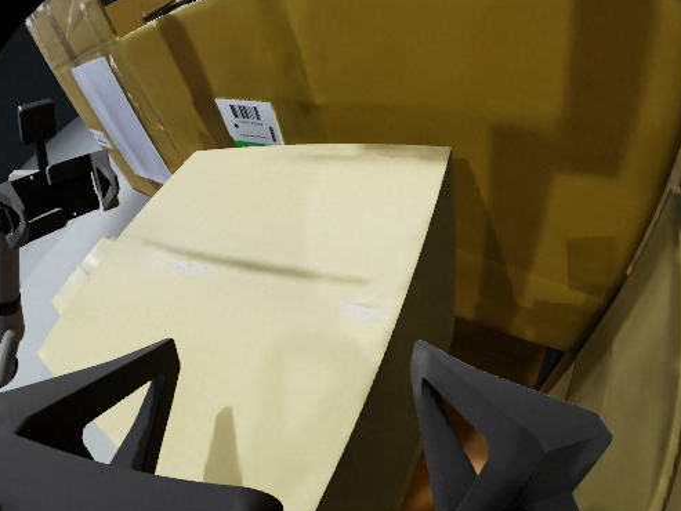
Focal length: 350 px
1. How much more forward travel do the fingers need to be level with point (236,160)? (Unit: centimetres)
20.1 cm
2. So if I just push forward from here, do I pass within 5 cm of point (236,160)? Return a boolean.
false
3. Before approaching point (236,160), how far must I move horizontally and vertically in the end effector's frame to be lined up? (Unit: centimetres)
6.1 cm left, 4.7 cm up
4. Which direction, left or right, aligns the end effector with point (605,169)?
right
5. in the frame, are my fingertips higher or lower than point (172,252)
lower
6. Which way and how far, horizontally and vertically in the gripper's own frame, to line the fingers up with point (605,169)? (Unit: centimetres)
19.5 cm right, 7.0 cm up
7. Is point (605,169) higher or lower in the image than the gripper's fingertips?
higher
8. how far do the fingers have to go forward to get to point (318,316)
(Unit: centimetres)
3.9 cm
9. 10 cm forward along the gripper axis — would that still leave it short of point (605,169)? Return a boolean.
false
